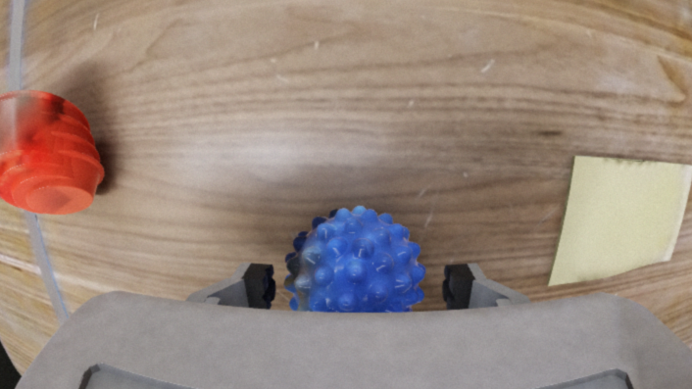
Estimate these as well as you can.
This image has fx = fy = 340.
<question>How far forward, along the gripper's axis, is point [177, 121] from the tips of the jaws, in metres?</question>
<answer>0.028 metres.</answer>
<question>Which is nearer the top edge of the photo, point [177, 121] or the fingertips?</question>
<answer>Point [177, 121].</answer>
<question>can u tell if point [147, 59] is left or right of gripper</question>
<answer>Left.</answer>
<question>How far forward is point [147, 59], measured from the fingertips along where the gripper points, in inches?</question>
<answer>1.1 inches.</answer>
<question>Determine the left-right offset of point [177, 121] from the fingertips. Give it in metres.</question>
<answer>0.097 metres left.</answer>
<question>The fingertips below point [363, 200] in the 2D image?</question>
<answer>Yes.</answer>
